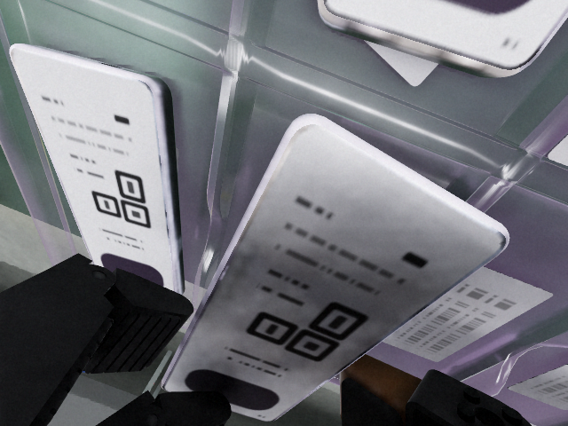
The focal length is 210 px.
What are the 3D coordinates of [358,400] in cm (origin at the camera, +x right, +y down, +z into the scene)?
(2.6, 6.7, 7.5)

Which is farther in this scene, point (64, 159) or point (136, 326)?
point (64, 159)

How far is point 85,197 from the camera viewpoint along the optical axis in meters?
0.11

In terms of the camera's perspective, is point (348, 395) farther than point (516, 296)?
No

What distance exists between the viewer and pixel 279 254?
5.8cm

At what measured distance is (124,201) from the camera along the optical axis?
109 mm

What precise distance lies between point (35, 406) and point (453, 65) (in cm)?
11.8

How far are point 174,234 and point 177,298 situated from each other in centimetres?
4.6

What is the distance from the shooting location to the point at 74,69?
0.260 feet

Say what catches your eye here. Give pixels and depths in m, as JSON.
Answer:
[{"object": "light grey triangle", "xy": [415, 74], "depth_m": 0.069}]

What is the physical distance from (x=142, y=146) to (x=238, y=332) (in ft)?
0.28

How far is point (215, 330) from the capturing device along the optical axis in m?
0.08

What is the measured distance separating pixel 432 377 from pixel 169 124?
0.14 metres

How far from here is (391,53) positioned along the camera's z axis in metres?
0.07

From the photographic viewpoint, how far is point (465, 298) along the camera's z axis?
0.11m

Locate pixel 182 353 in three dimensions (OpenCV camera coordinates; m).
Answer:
(-0.041, 0.057, 0.085)

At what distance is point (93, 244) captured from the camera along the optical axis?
0.13 meters
